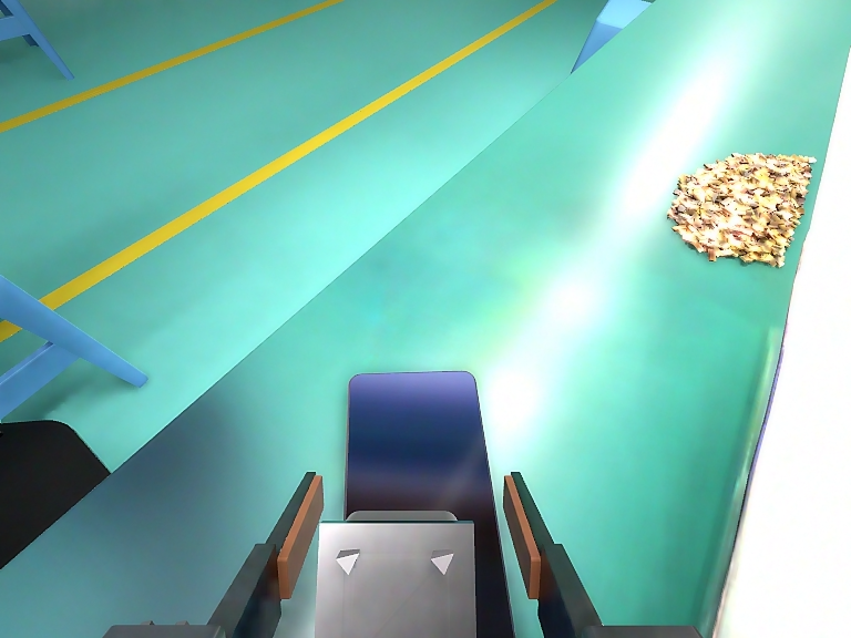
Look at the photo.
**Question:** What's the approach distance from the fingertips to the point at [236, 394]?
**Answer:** 8.6cm

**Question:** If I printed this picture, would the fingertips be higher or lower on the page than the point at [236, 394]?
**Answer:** Lower

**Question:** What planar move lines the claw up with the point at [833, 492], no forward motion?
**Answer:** Right by 24.4cm, then down by 4.5cm

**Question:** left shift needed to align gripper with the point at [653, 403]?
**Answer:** No

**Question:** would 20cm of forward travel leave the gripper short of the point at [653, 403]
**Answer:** No

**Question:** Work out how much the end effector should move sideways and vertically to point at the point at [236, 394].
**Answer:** Left by 10.9cm, then up by 0.8cm

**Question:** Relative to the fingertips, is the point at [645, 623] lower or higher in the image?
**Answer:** Lower

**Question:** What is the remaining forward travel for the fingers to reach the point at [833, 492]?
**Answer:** 6.6cm

